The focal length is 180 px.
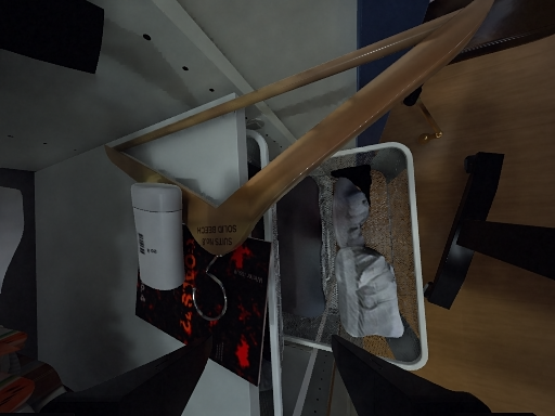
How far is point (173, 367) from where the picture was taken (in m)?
0.089

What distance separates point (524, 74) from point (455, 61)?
0.655 m

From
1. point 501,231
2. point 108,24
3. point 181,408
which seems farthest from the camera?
point 501,231

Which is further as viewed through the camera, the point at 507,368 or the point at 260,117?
the point at 507,368

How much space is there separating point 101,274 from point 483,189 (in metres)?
1.114

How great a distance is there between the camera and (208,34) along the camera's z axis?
16.5cm

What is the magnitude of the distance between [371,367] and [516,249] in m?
0.628

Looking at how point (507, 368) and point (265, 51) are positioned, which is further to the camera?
point (507, 368)

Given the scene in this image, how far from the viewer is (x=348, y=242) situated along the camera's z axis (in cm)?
43.0

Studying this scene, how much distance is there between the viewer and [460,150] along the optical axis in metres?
0.777

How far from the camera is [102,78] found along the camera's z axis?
165mm

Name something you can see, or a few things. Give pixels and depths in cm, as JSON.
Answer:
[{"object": "white container", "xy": [154, 233], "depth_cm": 17.3}, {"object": "crumpled light grey cloth", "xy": [358, 299], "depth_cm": 40.0}, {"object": "grey socks", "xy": [347, 223], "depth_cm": 42.6}, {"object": "wooden hanger", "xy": [263, 191], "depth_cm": 15.8}, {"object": "drawer", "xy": [402, 350], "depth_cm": 37.0}]

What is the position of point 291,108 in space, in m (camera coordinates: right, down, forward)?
(0.022, -0.162, 0.291)

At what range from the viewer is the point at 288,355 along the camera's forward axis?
0.402 metres

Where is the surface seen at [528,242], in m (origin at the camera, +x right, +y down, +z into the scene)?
(0.567, 0.077, 0.402)

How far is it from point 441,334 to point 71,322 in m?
1.274

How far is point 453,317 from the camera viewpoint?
2.572 ft

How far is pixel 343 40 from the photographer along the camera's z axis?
179 millimetres
